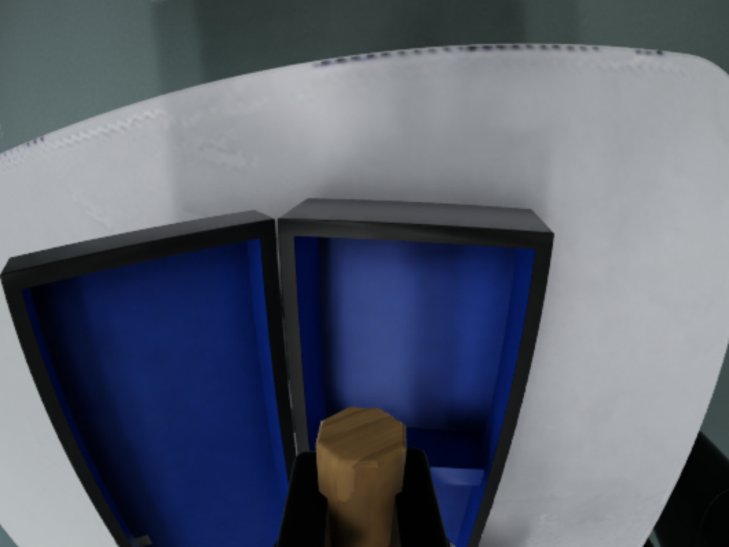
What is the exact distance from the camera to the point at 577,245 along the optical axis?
11.0 cm

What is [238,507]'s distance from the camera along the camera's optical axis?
0.417 ft

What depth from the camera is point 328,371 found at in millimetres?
133

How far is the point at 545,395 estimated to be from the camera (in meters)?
0.13

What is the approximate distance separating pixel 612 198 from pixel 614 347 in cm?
4.7

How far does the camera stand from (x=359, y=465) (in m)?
0.05

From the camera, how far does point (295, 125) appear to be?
0.365ft

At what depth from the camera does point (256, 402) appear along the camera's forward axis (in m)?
0.12

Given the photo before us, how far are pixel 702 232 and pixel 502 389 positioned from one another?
0.08m

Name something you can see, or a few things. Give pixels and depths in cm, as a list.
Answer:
- case [153, 307]: 9.3 cm

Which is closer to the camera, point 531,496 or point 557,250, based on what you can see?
point 557,250

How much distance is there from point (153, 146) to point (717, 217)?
0.18 metres

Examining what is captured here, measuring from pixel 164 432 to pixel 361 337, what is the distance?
0.06 meters

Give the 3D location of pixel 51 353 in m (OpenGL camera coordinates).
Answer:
(-0.072, -0.019, -0.080)

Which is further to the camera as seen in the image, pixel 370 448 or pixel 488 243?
pixel 488 243

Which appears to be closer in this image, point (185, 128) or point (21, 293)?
point (21, 293)

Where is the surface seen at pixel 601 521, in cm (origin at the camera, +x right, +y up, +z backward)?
(10.5, -10.9, -14.7)

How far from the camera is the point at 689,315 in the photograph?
4.35 inches
